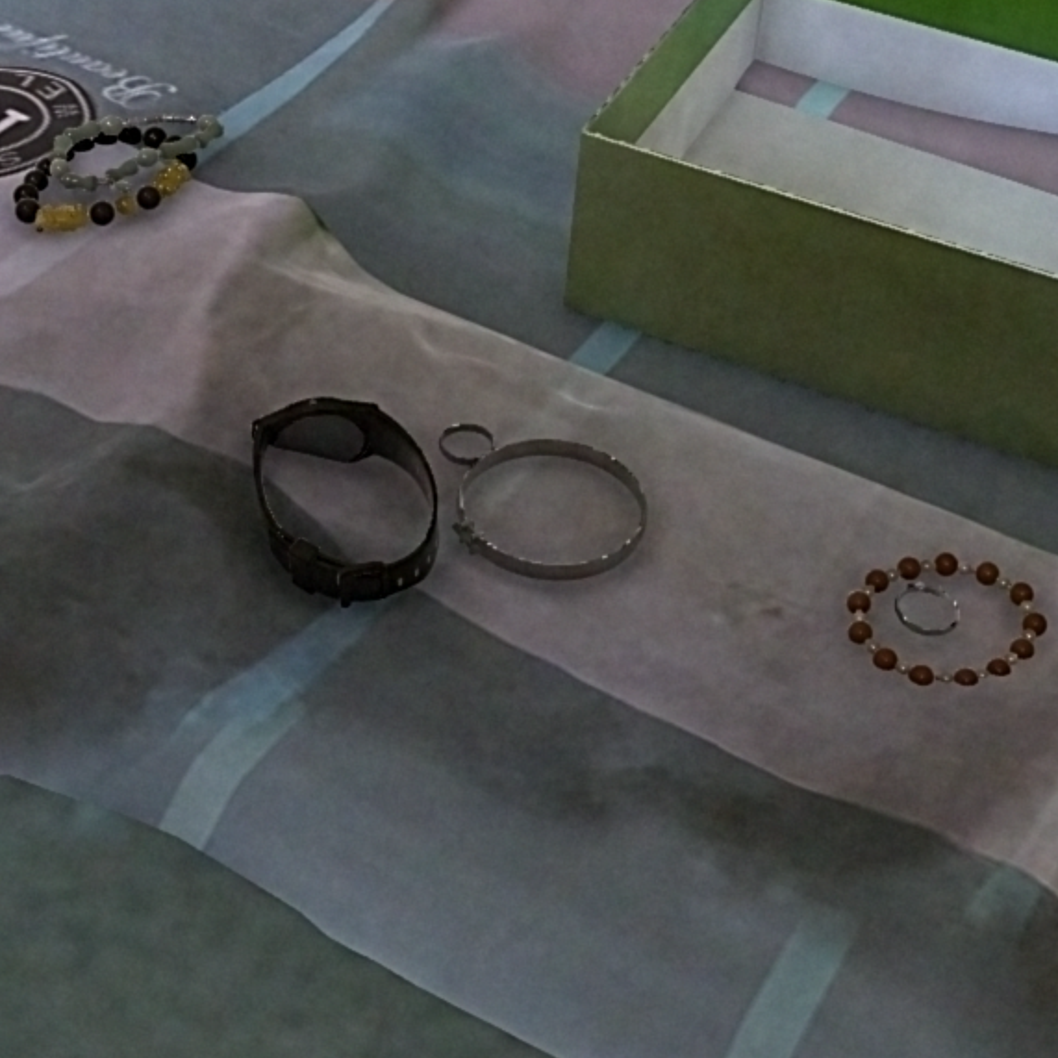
Edge to edge, the silver bangle spans 6.0 centimeters.
A gripper closing on the black band watch at 360,430 needs an opening of about 5.3 centimeters.
